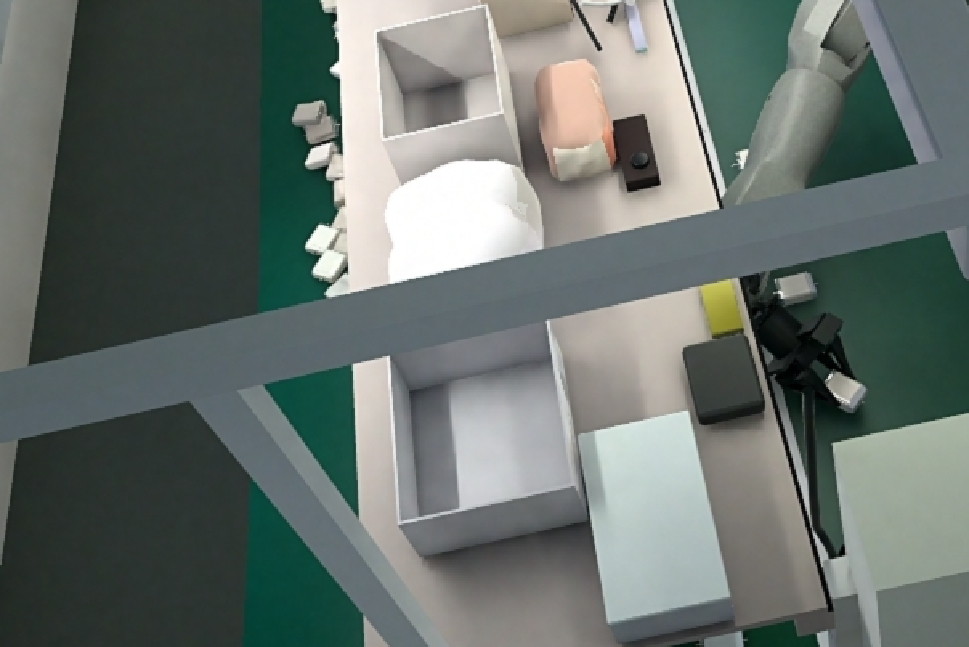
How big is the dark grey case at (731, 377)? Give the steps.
True span ≈ 6.9 cm
Edges: (689, 387), (757, 372)
Apparent span = √((757 − 689)² + (387 − 372)²) = 70 px
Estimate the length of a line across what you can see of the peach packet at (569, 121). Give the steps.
True span ≈ 8.2 cm
Edges: (539, 129), (607, 113)
Apparent span = √((607 − 539)² + (129 − 113)²) = 70 px
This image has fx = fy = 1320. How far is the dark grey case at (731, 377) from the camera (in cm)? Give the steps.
Depth = focal length × true span ÷ apparent span = 1320 × 6.9 ÷ 70 = 130.1 cm
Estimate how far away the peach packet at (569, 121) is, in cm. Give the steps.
Depth = focal length × true span ÷ apparent span = 1320 × 8.2 ÷ 70 = 154.6 cm
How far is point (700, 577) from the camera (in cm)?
117.8
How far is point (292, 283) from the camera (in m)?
2.080
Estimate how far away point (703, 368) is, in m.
1.339
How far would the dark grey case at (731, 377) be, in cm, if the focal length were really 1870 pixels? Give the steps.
Depth = focal length × true span ÷ apparent span = 1870 × 6.9 ÷ 70 = 184.3 cm
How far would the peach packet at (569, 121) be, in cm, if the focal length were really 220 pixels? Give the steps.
Depth = focal length × true span ÷ apparent span = 220 × 8.2 ÷ 70 = 25.8 cm
